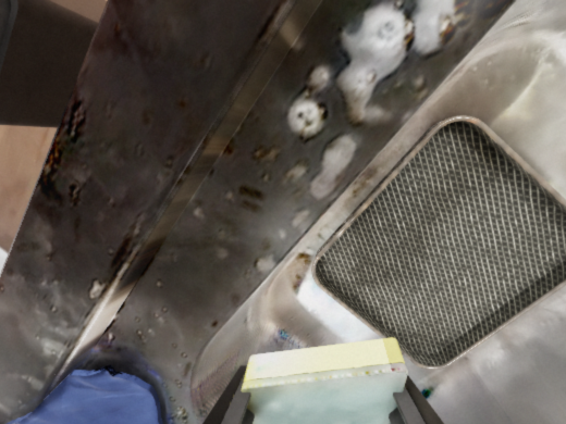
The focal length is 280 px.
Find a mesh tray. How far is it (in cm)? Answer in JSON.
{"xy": [416, 265], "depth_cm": 34.7}
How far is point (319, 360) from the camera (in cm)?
14.5
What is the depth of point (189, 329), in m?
0.21
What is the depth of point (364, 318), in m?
0.36
